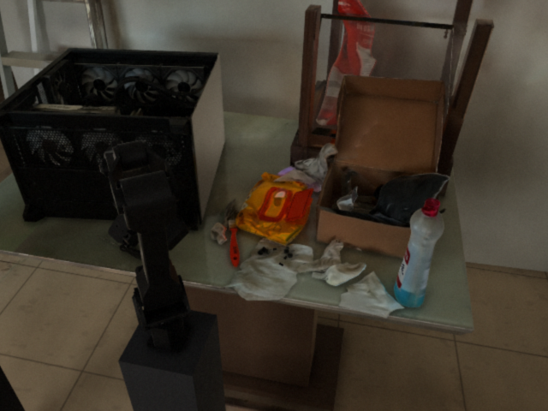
Question: Along the viewing direction, how far away is the cleaning liquid bottle at (428, 230) in m? Digits only.
Answer: 0.853

Question: The yellow wet wipes pack at (278, 207) nearer to the lens than the large white cloth at (277, 283)?
Answer: nope

Question: How much distance separates the camera from point (281, 354) in m? Digits only.
Answer: 1.620

